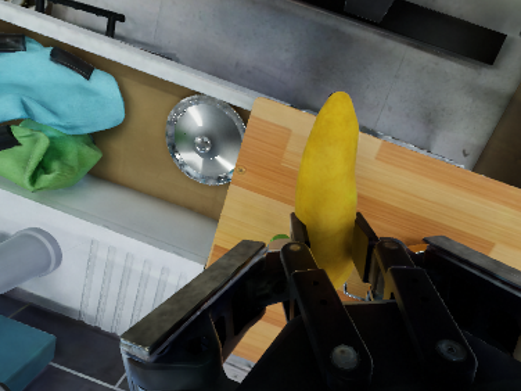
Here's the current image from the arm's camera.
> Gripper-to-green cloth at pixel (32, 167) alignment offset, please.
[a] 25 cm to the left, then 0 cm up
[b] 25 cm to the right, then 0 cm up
[a] 25 cm to the left, then 0 cm up
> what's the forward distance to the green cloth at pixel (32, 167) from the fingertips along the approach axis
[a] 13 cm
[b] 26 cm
[a] 13 cm
